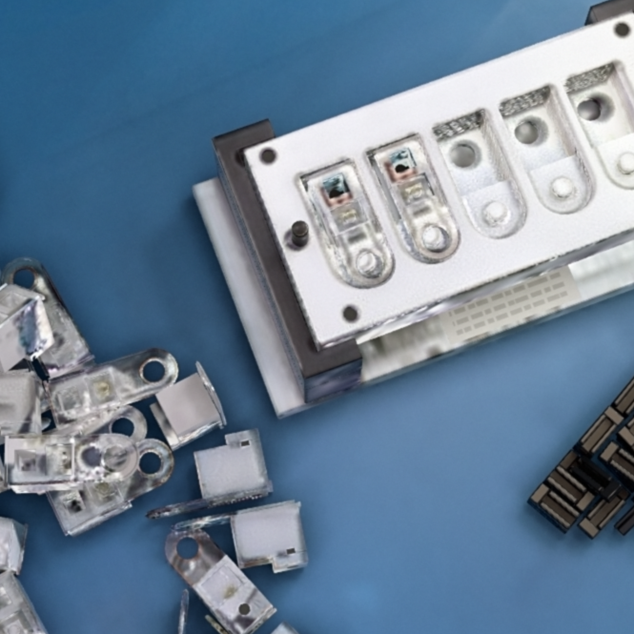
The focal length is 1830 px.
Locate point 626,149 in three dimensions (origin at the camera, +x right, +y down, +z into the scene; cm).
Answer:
(11.0, -6.0, 64.7)

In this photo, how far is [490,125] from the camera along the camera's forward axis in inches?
25.46

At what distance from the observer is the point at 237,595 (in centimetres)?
63.7

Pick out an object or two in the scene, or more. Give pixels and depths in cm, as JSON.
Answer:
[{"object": "black clip", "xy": [598, 482], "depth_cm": 65.8}, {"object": "clear housing", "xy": [25, 475], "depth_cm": 63.1}]

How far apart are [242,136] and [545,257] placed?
0.377ft

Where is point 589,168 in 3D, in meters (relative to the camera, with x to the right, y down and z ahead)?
(0.096, -0.052, 0.642)

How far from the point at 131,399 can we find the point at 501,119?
165 millimetres

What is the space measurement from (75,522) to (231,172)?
134 millimetres

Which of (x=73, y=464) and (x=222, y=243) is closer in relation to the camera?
(x=73, y=464)

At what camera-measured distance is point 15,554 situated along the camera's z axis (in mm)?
655

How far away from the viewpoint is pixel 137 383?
65.8 centimetres

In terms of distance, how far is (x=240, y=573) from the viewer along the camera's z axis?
643mm

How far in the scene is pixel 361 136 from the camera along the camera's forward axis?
2.116 ft

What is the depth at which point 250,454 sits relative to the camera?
655 mm

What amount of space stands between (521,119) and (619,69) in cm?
4.0

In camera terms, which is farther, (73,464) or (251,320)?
(251,320)

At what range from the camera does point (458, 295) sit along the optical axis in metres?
0.633
